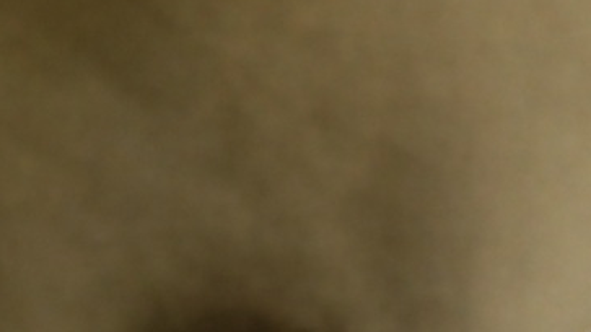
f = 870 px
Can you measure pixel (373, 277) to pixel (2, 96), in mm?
~55 mm
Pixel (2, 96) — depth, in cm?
~12.0 cm
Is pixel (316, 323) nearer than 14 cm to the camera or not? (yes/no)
yes
